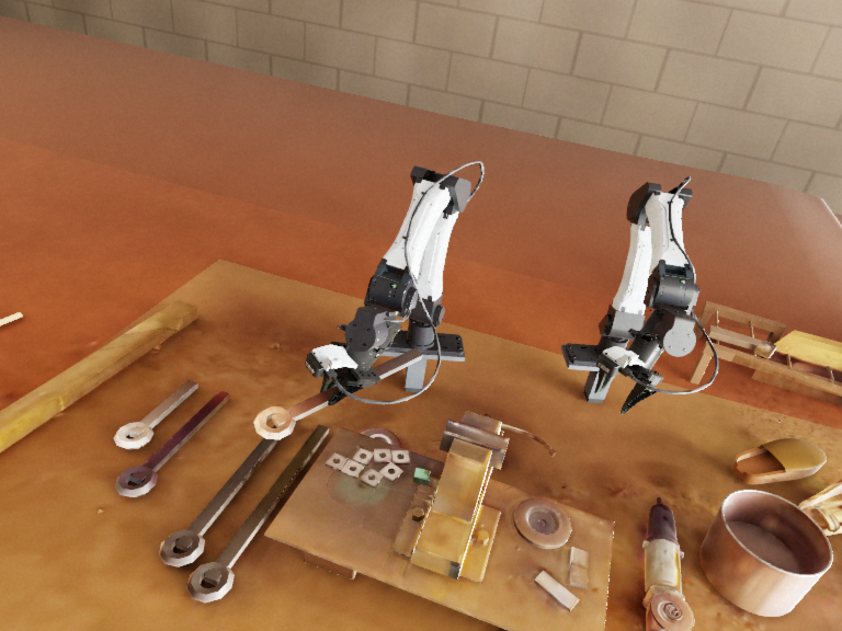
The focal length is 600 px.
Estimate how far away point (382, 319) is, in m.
1.04
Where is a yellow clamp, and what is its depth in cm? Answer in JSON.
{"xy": [454, 521], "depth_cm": 95.7}
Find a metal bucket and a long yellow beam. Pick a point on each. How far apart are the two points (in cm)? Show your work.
Metal bucket: pixel (769, 543), depth ≈ 115.6 cm
Long yellow beam: pixel (50, 394), depth ≈ 124.2 cm
Gap in the image plane ≈ 146.2 cm
Depth gap = 124.2 - 115.6 = 8.6 cm
Distance = sqrt(gap in the image plane^2 + depth gap^2) = sqrt(146.2^2 + 8.6^2) = 146.5 cm
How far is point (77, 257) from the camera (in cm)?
174.6
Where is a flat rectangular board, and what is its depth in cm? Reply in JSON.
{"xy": [363, 529], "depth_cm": 97.9}
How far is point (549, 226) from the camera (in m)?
2.39
